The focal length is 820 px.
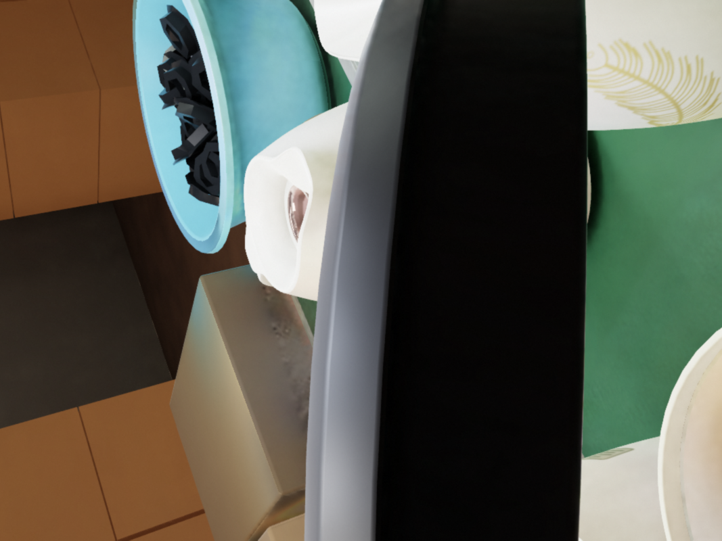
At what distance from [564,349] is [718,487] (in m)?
0.231

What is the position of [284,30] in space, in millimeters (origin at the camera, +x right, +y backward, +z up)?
(-73, -790, 230)

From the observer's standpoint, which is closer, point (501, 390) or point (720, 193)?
point (501, 390)

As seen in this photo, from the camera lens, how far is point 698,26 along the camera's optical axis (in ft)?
0.976

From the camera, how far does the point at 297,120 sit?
31.14 inches

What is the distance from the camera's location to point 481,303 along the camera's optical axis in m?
0.069

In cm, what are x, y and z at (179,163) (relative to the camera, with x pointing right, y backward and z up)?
(-21.3, -97.3, 12.6)

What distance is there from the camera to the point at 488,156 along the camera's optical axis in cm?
7.3

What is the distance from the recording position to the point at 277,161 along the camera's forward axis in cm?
46.6

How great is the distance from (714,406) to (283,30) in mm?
629

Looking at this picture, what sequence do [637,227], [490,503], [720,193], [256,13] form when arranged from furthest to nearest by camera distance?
[256,13] → [637,227] → [720,193] → [490,503]

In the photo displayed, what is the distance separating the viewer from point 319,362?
7.4 centimetres

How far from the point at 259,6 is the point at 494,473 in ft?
2.569

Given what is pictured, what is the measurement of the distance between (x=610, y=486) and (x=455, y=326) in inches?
11.33

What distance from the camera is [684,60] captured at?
30.7 cm

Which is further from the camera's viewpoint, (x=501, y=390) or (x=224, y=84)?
(x=224, y=84)

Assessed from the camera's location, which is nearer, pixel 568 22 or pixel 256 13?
pixel 568 22

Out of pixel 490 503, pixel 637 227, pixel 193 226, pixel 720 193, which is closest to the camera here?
pixel 490 503

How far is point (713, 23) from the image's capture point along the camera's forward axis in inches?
11.77

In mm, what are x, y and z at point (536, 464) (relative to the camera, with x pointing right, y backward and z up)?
(14, -66, -16)

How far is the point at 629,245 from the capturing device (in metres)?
0.509

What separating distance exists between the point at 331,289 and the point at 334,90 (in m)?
0.769
